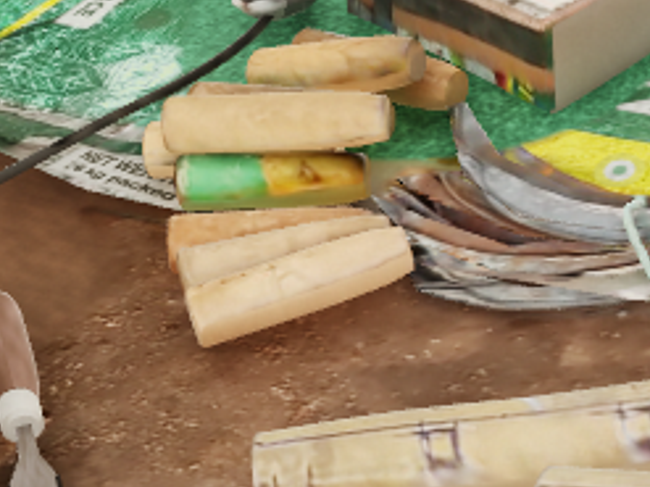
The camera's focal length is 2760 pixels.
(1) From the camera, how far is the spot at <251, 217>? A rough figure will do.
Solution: It's about 1.4 meters away.
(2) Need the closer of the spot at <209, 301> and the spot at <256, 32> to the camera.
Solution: It looks like the spot at <209, 301> is nearer.
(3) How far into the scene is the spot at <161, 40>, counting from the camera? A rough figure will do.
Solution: 1.7 meters from the camera.
